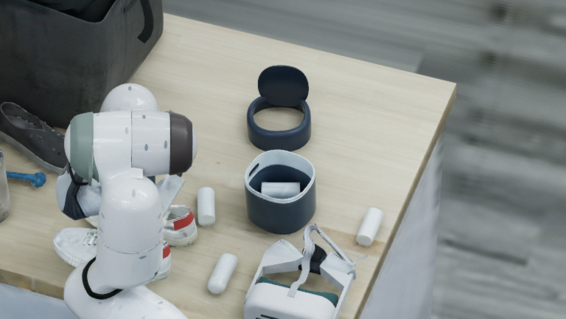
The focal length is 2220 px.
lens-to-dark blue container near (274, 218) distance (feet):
14.5
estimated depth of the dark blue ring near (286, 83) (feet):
15.2
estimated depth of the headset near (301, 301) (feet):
13.9
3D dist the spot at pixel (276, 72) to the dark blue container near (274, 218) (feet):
1.2
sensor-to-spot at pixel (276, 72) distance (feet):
15.2
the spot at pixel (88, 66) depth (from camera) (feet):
14.8
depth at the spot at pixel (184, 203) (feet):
14.8
